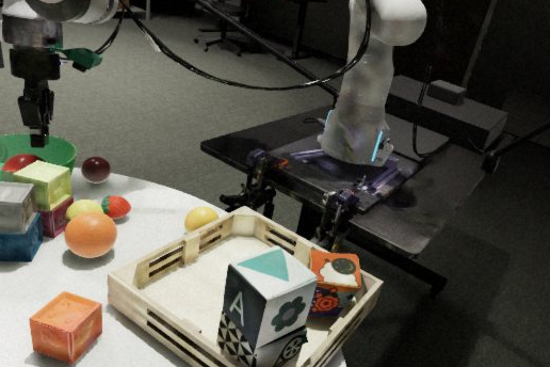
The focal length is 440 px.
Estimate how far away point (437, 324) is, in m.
1.819
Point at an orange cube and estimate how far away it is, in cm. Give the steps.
Position in the image: (63, 329)
Edges: (33, 315), (97, 337)
Apparent size = √((97 − 33)² + (337 − 315)²) = 68 px
Actual size ≈ 8.2 cm
Depth = focal length × actual size / apparent size = 440 × 8.2 / 68 = 53.1 cm
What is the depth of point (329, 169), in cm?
108.1
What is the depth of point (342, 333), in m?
0.623
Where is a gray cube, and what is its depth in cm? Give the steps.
Position in the image: (16, 202)
Edges: (4, 232), (6, 182)
Apparent size = √((6 − 4)² + (232 − 182)²) = 50 px
Actual size ≈ 7.3 cm
Depth = focal length × actual size / apparent size = 440 × 7.3 / 50 = 64.2 cm
